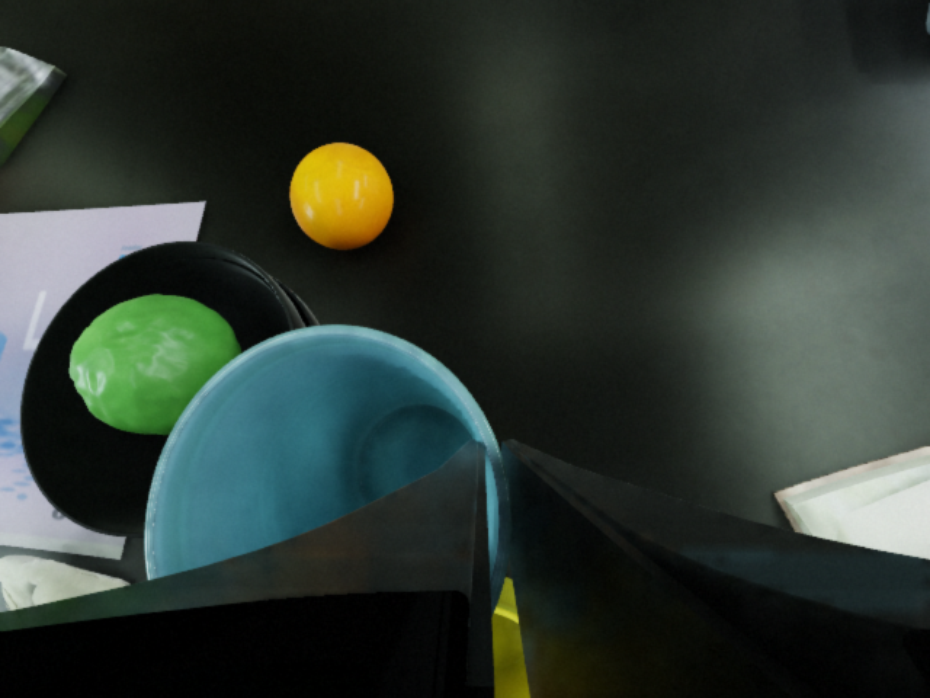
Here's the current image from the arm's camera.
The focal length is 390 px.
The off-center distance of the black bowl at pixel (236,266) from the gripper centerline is 0.149 meters to the left.
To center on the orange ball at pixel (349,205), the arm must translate left.
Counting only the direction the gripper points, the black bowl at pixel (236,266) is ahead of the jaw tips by 0.167 meters.
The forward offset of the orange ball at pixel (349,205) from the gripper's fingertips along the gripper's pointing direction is 0.221 meters.
